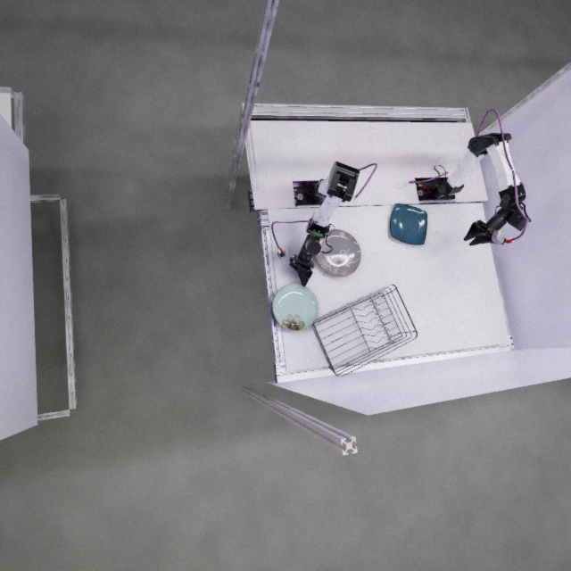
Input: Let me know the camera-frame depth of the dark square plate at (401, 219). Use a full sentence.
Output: The depth of the dark square plate at (401, 219) is 1.87 m.
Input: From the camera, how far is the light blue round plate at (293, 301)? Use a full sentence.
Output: From the lens, the light blue round plate at (293, 301) is about 1.68 m away.
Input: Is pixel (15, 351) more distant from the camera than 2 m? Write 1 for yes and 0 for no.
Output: 0
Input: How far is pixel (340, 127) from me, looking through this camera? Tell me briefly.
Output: The distance between the lens and pixel (340, 127) is 1.90 m.
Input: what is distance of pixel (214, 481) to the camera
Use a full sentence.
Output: From the viewpoint of this photo, pixel (214, 481) is 2.19 m away.
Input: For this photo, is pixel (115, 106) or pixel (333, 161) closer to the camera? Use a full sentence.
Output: Checking pixel (115, 106) against pixel (333, 161), the one with less depth is pixel (333, 161).
